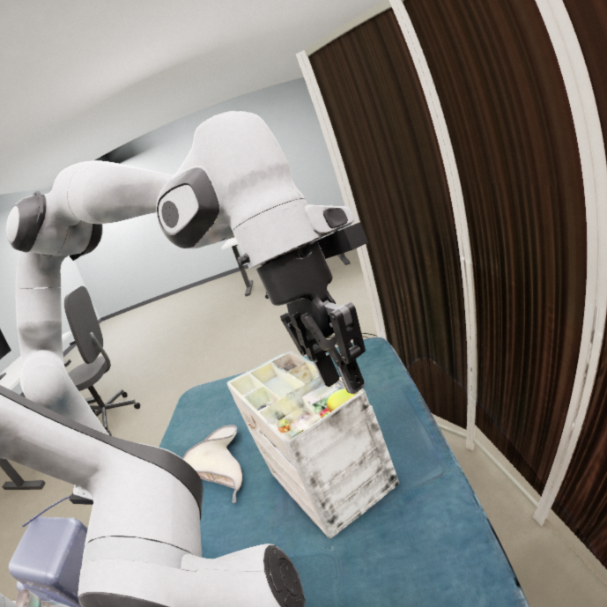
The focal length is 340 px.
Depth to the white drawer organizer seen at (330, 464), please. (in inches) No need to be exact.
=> Roughly 17in
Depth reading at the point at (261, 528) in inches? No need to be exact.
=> Roughly 20in
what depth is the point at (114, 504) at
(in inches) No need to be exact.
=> Roughly 8in
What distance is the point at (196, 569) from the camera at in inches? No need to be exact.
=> Roughly 7in
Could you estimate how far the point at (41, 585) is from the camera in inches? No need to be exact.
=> Roughly 15in
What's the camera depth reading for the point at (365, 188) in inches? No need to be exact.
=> Roughly 46in
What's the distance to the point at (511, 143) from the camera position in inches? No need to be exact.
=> Roughly 24in
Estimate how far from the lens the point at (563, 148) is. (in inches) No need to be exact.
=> Roughly 19in
